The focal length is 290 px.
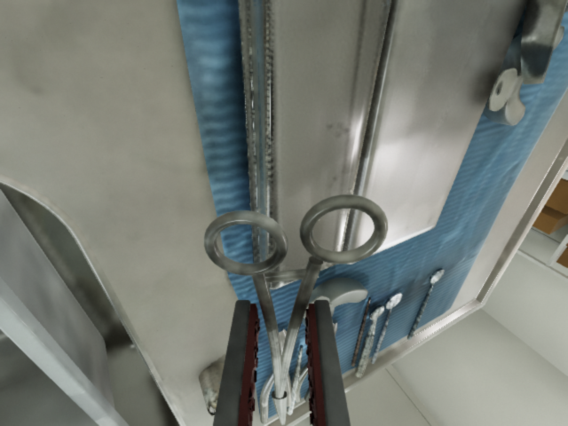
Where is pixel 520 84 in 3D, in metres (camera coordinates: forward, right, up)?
(0.203, 0.165, 0.089)

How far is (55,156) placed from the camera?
0.113m

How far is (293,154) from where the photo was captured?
0.145 m

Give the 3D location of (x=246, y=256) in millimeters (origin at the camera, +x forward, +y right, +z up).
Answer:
(188, -24, -28)

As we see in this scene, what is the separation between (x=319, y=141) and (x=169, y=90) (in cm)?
7.2

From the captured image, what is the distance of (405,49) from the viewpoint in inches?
5.49

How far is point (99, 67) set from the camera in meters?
0.106

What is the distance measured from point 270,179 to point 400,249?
0.186 metres

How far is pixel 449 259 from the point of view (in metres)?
0.352

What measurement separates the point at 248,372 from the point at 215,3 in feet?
0.425

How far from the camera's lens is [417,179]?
20.6 cm

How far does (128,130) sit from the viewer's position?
0.396ft

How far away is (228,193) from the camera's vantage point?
6.17 inches

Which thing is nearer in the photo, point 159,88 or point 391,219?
point 159,88

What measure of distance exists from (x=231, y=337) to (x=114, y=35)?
0.368ft

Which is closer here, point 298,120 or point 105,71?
point 105,71

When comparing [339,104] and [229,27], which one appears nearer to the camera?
[229,27]
